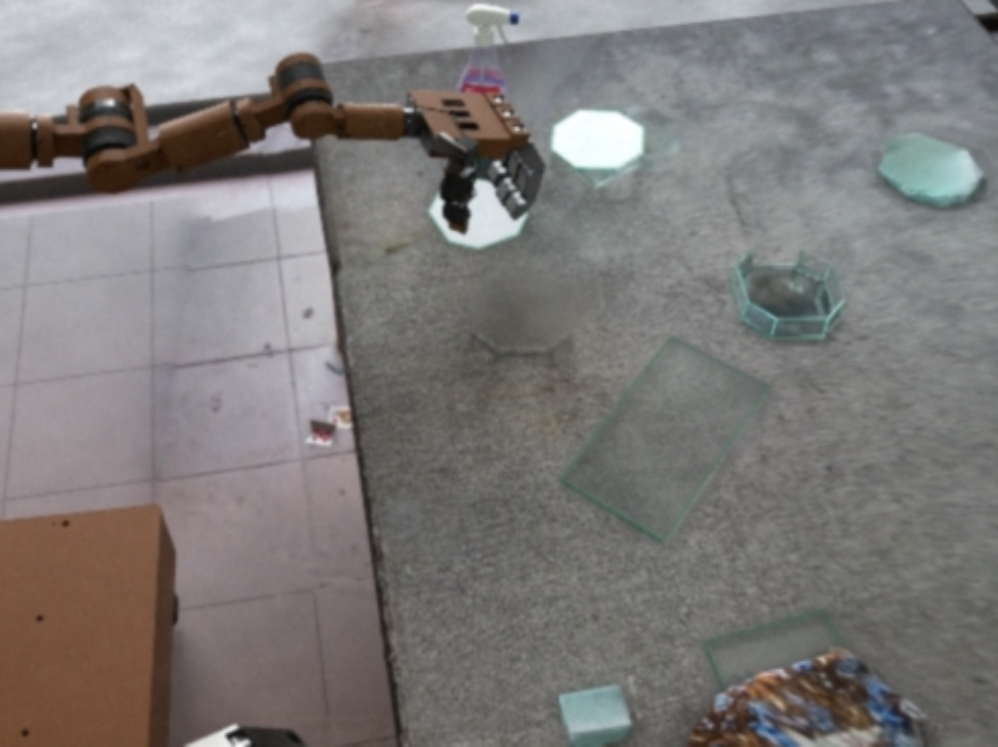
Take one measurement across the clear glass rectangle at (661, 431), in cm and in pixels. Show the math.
True size ≈ 15.5 cm
Endpoints: (618, 402), (716, 468)
Size in the image = √((716 - 618)² + (468 - 402)²) = 118 px
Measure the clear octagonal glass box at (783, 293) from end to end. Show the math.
True size ≈ 15.3 cm
Endpoints: (733, 293), (842, 293)
Size in the image = 842 - 733 = 109 px
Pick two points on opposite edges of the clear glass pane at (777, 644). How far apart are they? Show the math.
True size ≈ 15.4 cm
Endpoints: (712, 667), (832, 626)
Size in the image = √((832 - 712)² + (667 - 626)²) = 127 px
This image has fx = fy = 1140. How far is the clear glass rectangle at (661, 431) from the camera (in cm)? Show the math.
Depth = focal length × true size / size in the image = 1140 × 15.5 / 118 = 149.7 cm
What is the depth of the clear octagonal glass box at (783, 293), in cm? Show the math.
Depth = focal length × true size / size in the image = 1140 × 15.3 / 109 = 160.0 cm
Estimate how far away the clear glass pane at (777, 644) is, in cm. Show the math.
Depth = focal length × true size / size in the image = 1140 × 15.4 / 127 = 138.2 cm
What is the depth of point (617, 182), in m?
1.868
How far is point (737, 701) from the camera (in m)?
1.234
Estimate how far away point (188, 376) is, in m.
2.596
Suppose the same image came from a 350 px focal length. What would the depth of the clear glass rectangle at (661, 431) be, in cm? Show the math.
Depth = focal length × true size / size in the image = 350 × 15.5 / 118 = 46.0 cm
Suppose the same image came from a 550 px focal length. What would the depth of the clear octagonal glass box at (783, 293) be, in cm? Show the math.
Depth = focal length × true size / size in the image = 550 × 15.3 / 109 = 77.2 cm
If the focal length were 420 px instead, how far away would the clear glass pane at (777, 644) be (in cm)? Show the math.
Depth = focal length × true size / size in the image = 420 × 15.4 / 127 = 50.9 cm
